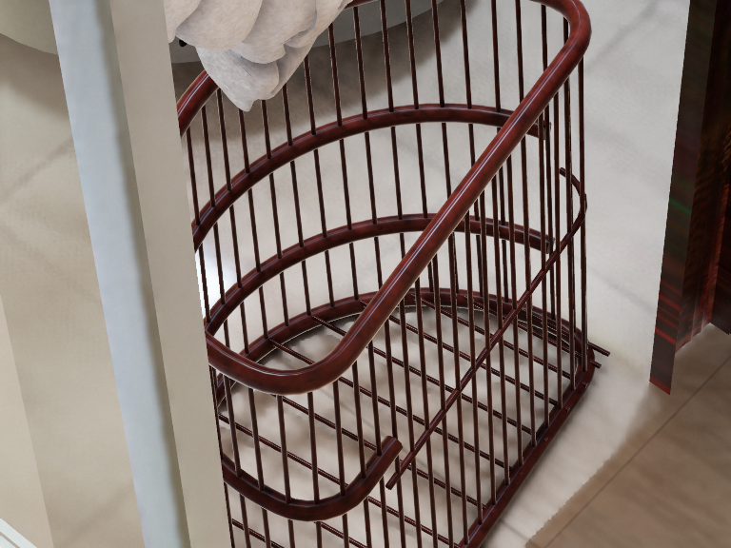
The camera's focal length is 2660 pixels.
nearer to lens (the reddish-brown basket located at (345, 359) / point (563, 228)): the reddish-brown basket located at (345, 359)
Distance (point (644, 136), point (65, 71)): 1.2 m
deeper of point (340, 305) and point (372, 463): point (340, 305)
point (644, 136) distance from lens: 2.4 m
farther item, point (65, 71) vs point (251, 288): point (251, 288)
distance from camera to point (323, 313): 2.3 m
